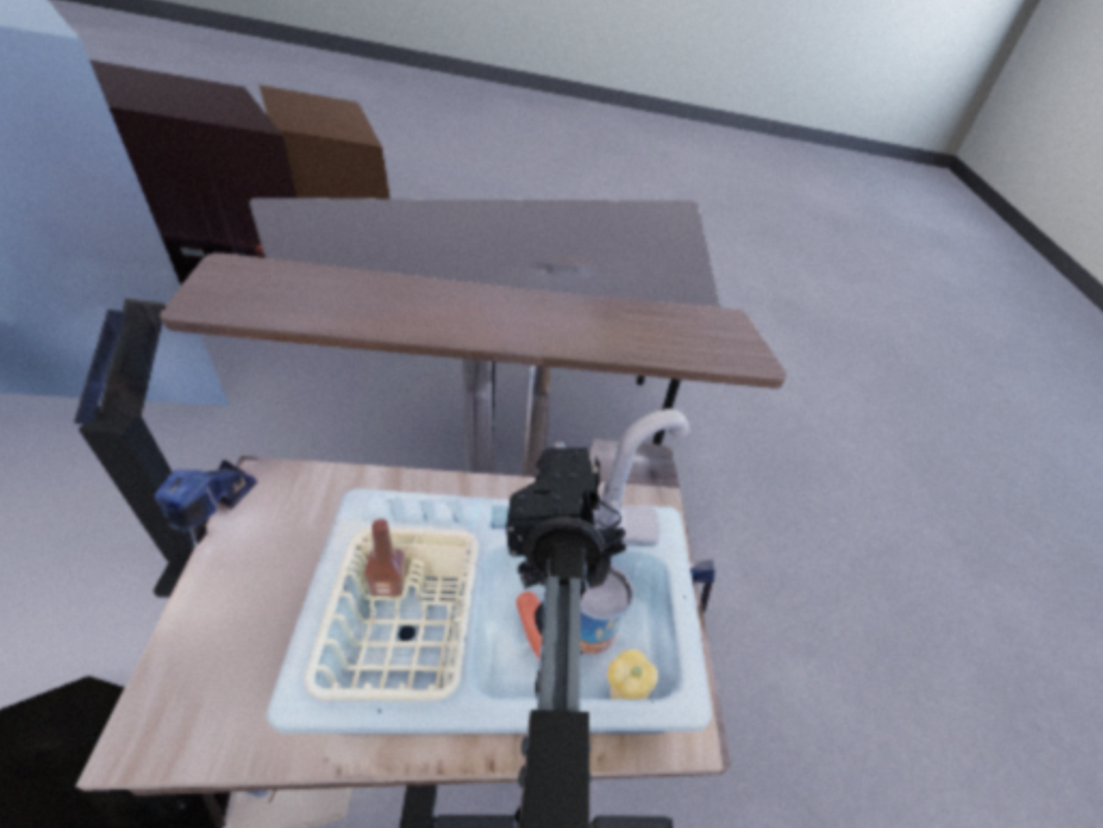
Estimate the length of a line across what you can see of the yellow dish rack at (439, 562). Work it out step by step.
Real size ≈ 13.2 cm
Edges: (327, 606), (466, 626)
Size in the image = √((466 - 327)² + (626 - 606)²) = 140 px
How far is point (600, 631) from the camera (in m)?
0.614
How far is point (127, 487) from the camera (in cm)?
118.0
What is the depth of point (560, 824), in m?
0.243
